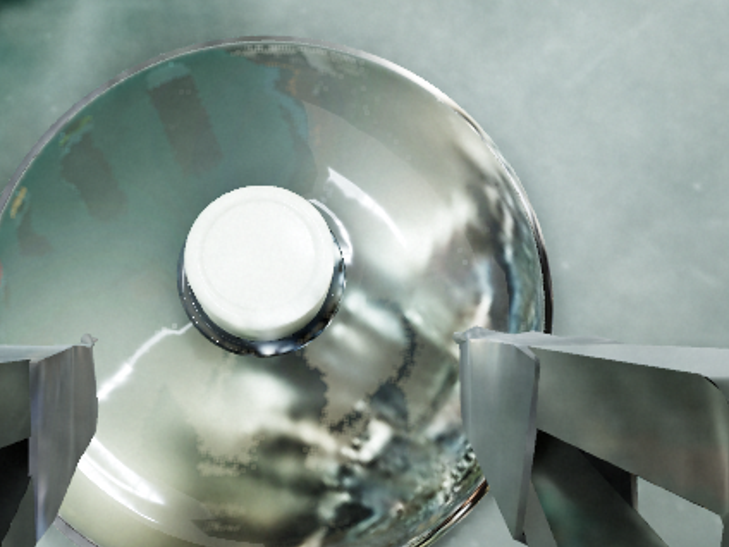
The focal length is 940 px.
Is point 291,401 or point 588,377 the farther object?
point 291,401

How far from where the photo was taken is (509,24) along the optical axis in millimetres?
212

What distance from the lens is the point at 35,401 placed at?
11.0 centimetres

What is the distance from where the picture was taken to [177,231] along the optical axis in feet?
0.580

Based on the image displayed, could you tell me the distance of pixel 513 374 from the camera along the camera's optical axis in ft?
0.375

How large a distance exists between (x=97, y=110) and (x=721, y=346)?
0.135m

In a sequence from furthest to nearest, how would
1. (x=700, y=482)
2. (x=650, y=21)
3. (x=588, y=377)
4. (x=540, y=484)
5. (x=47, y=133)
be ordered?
1. (x=650, y=21)
2. (x=47, y=133)
3. (x=540, y=484)
4. (x=588, y=377)
5. (x=700, y=482)

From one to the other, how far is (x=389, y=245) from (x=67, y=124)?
7.0cm

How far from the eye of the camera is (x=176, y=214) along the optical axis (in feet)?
0.583

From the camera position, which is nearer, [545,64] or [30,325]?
[30,325]

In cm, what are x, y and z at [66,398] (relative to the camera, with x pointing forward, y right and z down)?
(12.0, -3.9, 1.6)

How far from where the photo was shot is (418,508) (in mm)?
170

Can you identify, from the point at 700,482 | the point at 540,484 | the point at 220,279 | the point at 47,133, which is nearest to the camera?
the point at 700,482

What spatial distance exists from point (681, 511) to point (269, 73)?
0.389 ft

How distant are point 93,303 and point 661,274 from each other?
11.5 centimetres

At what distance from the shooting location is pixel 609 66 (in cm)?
21.1

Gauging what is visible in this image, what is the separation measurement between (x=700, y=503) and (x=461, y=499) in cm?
10.8

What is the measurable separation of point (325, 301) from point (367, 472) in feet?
0.104

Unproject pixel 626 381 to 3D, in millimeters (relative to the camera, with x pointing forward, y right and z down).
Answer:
(82, 22, 9)

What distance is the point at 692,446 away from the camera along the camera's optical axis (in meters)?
0.070

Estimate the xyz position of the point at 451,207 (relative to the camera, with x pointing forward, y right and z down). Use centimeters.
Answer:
(18.3, 1.7, -1.3)

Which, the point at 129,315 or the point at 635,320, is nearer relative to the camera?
the point at 129,315

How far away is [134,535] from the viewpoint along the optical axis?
165 mm
